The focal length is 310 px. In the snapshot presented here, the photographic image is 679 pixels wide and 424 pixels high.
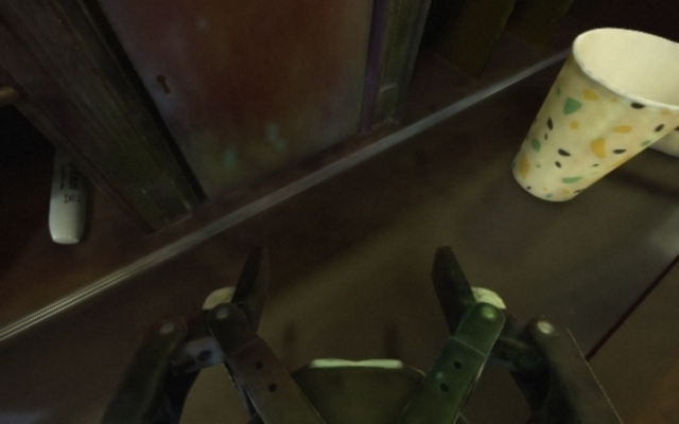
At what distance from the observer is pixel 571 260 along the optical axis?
0.244 m

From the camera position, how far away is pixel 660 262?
24.6 centimetres

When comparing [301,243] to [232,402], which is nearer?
[232,402]

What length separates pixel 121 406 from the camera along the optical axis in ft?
0.293

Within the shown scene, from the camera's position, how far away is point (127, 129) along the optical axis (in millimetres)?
169

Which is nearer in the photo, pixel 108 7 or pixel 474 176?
pixel 108 7

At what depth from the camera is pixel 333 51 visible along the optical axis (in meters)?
0.216

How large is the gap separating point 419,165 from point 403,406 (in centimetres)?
23.0

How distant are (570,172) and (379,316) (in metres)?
0.184

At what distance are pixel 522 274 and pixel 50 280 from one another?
339 mm

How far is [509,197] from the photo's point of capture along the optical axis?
27.5 centimetres

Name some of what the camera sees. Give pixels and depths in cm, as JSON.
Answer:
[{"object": "marker", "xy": [72, 223], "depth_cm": 22.5}, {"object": "white patterned coffee cup", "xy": [615, 110], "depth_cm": 19.0}]

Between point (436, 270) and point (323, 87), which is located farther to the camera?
point (323, 87)

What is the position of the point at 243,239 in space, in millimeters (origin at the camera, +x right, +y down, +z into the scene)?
(-75, 21, 243)

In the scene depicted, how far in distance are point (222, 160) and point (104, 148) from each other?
0.072 metres

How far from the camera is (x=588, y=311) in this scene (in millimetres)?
223

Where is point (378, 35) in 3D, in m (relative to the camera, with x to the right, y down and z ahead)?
(0.028, -0.127, 0.224)

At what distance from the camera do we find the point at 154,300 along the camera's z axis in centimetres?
21.5
